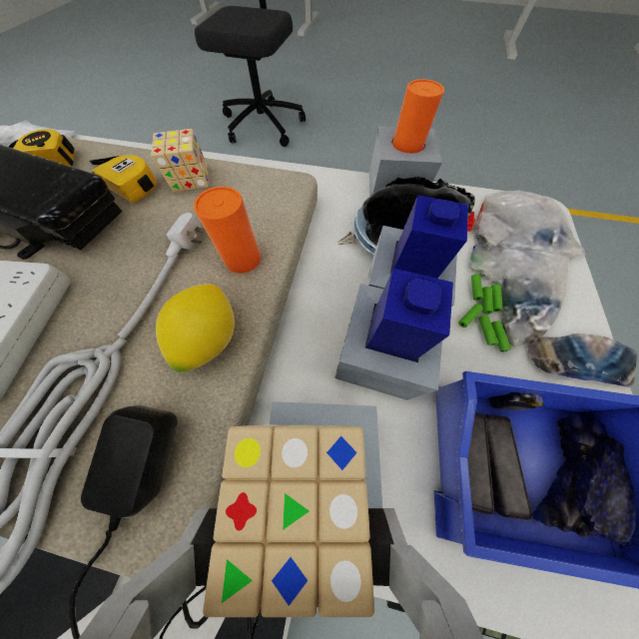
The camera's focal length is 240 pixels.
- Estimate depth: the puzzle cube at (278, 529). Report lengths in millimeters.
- ~85 mm
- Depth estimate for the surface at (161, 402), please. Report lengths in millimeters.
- ~238 mm
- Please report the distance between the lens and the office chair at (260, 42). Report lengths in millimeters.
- ~1261 mm
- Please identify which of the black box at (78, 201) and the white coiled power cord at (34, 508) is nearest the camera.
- the white coiled power cord
